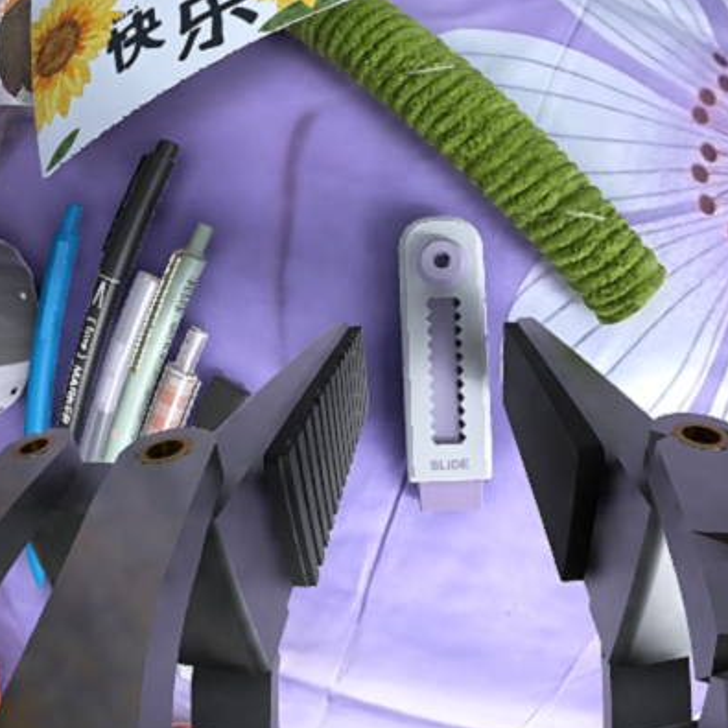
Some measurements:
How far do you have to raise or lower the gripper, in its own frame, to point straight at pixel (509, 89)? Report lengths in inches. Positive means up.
+2.9
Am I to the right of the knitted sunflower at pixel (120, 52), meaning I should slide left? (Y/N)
Y
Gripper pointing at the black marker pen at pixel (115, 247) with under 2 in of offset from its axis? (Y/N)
N
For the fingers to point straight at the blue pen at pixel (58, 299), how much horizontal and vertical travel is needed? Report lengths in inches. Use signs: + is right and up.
-4.9, +0.7
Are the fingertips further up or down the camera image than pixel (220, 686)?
up
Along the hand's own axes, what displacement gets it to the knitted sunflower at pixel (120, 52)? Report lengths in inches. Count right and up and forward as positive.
-3.6, +3.7, +0.8
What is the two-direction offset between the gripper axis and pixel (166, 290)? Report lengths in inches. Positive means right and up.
-3.0, +0.7
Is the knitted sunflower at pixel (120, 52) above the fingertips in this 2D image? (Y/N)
Y
